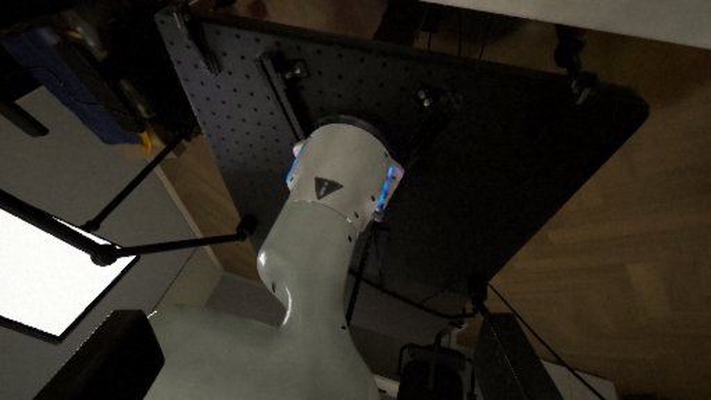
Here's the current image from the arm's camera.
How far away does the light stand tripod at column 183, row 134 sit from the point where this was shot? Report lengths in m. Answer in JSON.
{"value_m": 0.945}
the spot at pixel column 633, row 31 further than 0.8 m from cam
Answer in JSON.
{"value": false}
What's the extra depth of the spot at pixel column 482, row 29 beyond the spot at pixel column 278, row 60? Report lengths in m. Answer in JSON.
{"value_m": 0.617}
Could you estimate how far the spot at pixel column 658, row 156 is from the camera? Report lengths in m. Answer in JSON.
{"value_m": 1.201}
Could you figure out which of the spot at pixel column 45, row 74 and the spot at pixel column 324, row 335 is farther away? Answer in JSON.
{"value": "spot at pixel column 45, row 74"}
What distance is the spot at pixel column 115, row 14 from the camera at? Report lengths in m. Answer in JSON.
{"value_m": 0.890}
